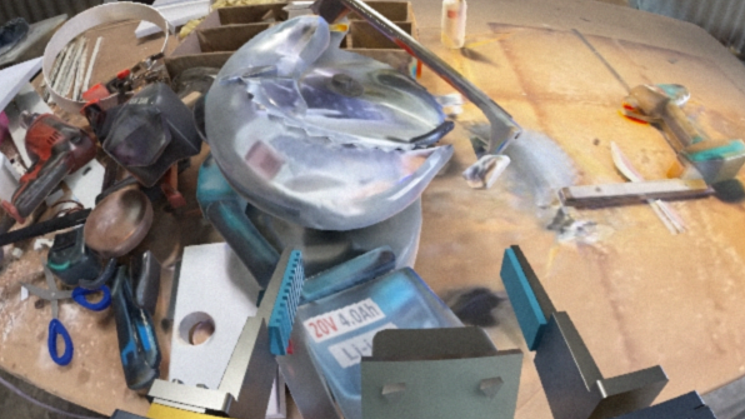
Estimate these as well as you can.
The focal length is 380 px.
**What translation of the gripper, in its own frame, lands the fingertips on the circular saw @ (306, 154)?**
The gripper should go 5.8 centimetres to the left, 1.7 centimetres up and 9.1 centimetres forward.

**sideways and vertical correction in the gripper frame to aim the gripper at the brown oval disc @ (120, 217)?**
The alignment correction needed for the brown oval disc @ (120, 217) in the gripper's frame is 27.3 centimetres to the left and 6.7 centimetres down.

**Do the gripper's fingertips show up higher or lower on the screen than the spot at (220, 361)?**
In the camera image, the gripper's fingertips appear higher than the spot at (220, 361).

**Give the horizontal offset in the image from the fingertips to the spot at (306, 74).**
That's 7.2 centimetres to the left.

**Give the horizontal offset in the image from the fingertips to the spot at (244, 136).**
That's 10.3 centimetres to the left.

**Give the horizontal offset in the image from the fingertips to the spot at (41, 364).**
That's 35.6 centimetres to the left.

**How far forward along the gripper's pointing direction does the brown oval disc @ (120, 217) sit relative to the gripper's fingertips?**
14.2 centimetres more.

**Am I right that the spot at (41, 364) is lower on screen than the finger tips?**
Yes.

